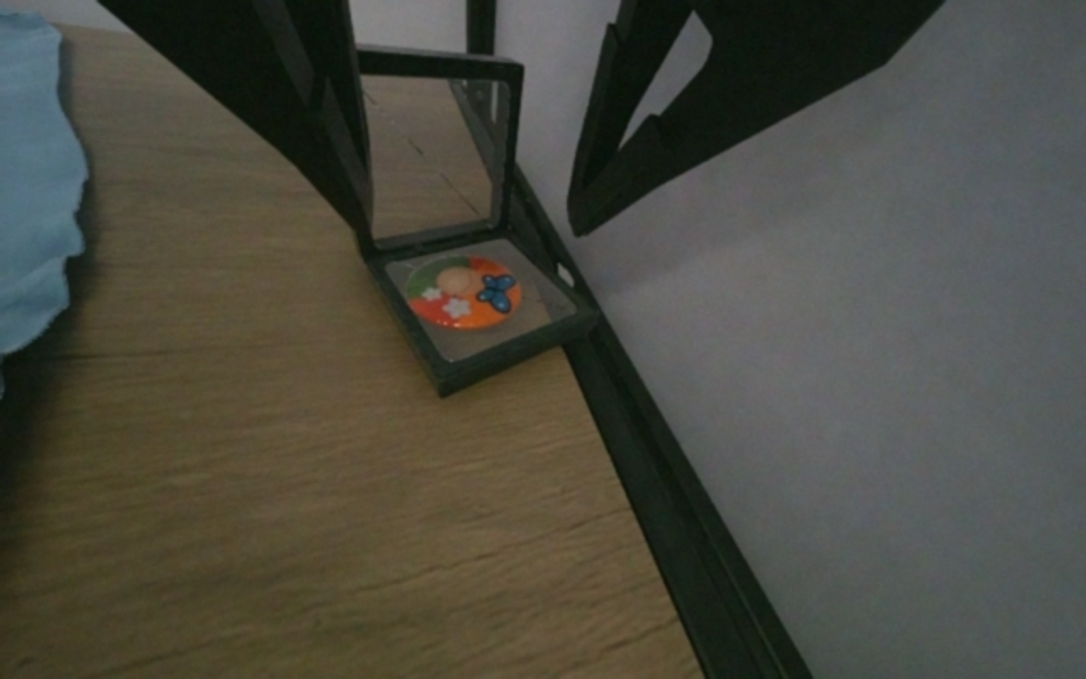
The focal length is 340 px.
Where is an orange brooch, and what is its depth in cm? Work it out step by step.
Pixel: (479, 299)
Edge pixels: (405, 291), (520, 291)
Span in the image = 520 - 405 = 115 px
True span ~ 4.2 cm
Depth = focal length * true span / span in the image = 340 * 4.2 / 115 = 12.4 cm
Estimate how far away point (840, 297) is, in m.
0.10
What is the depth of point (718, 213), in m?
0.14
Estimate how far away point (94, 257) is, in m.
0.12
